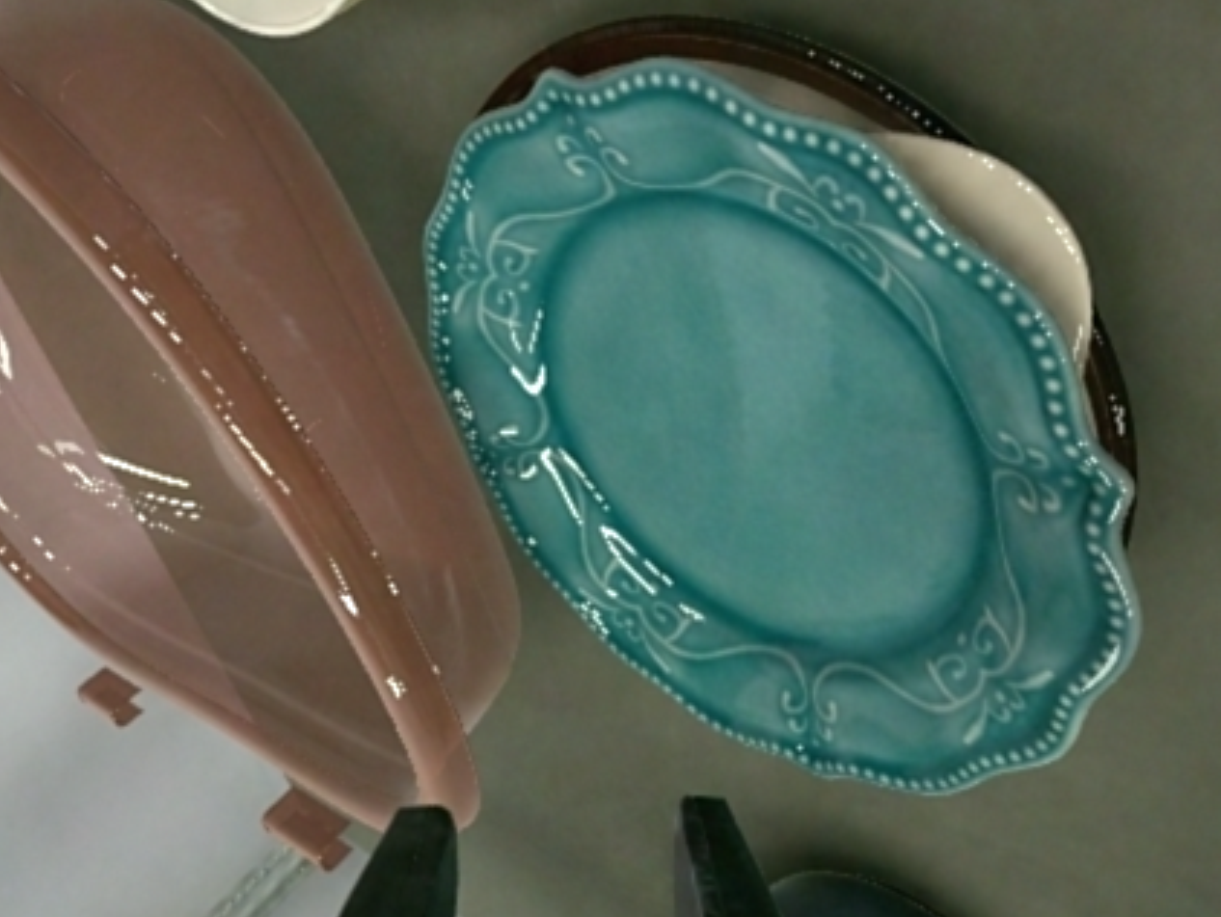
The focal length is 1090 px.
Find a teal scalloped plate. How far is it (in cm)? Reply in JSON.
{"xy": [950, 553], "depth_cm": 25.8}
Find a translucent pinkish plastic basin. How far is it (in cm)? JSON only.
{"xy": [50, 166], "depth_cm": 26.3}
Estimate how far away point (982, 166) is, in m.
0.193
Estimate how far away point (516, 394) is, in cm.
33.5
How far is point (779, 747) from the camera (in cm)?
31.9
